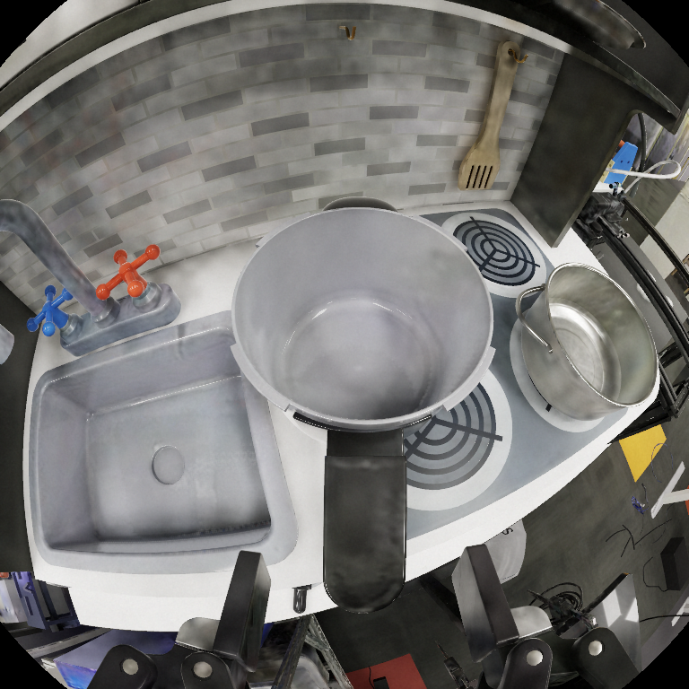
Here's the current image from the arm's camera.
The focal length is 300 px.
If I'm looking through this camera, how far away is the grey pot @ (356, 374)?
[1] 20.4 cm
[2] 33.2 cm
Answer:
[1]
which is nearer, the spot at pixel (403, 623) or the wooden spatula @ (487, 165)
[1] the spot at pixel (403, 623)
[2] the wooden spatula @ (487, 165)
Answer:
[2]
Which is nearer to the camera, would you say: the silver pot @ (584, 320) or the spot at pixel (109, 570)?
[1] the spot at pixel (109, 570)
[2] the silver pot @ (584, 320)
Answer:
[1]
